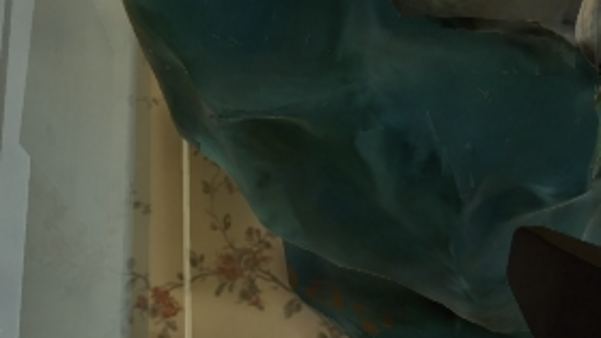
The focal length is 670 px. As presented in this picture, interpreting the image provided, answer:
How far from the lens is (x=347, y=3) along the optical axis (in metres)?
0.23

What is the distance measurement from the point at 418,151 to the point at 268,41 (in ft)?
0.21

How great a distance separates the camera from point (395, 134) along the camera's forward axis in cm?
22.1

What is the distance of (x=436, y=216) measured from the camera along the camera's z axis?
24.9cm

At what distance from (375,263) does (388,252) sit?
23 millimetres

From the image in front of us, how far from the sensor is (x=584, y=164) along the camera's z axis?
23.6 cm

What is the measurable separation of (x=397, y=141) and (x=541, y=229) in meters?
0.11

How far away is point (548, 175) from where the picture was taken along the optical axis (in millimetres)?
239

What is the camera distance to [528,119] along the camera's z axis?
8.80 inches

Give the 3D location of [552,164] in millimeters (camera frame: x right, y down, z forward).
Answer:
(79, -2, 236)

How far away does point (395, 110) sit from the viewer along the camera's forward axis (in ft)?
0.71

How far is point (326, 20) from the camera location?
23.0cm

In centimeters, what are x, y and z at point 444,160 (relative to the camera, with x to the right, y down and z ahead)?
(4.4, -0.3, 22.6)

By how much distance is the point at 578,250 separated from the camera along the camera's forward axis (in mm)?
105

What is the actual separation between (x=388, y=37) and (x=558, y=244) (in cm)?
13.1

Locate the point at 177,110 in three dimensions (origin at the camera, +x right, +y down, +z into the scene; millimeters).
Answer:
(-57, -27, 303)
